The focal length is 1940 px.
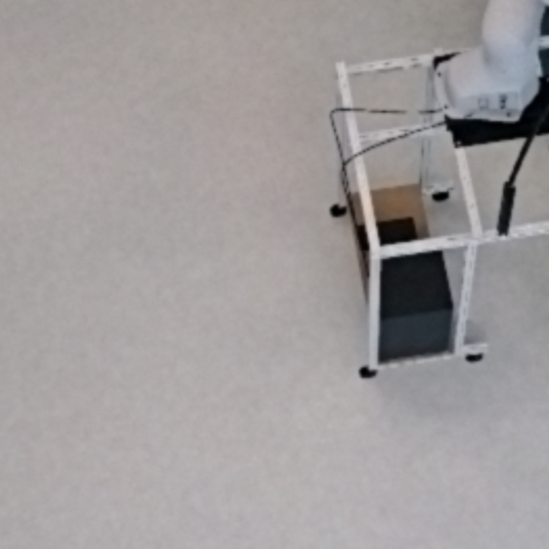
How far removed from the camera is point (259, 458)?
4637 mm

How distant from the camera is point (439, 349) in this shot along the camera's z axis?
15.139 feet

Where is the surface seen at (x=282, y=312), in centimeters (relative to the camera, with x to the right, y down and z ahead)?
(2.1, 9.3, 478.7)

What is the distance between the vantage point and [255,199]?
16.125 feet

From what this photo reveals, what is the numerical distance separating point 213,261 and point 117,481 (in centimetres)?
60.9

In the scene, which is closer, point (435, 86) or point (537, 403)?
point (435, 86)

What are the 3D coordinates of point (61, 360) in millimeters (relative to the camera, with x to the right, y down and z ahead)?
(-522, 209, 4757)

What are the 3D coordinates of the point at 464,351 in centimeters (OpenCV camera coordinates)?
(45.5, 18.5, 464.6)

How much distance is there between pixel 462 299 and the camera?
170.74 inches

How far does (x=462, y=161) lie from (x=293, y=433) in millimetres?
899

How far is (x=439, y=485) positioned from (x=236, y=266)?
751 mm

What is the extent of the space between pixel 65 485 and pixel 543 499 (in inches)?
44.54

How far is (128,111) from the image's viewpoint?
5031 millimetres

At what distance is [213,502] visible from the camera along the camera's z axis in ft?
15.083

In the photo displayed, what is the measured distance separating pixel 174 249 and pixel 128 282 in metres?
0.144

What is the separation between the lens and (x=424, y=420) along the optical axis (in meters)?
4.660

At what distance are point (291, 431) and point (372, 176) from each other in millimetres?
712

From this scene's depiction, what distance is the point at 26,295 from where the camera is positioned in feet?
15.848

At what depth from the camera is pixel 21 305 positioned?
482.0 centimetres
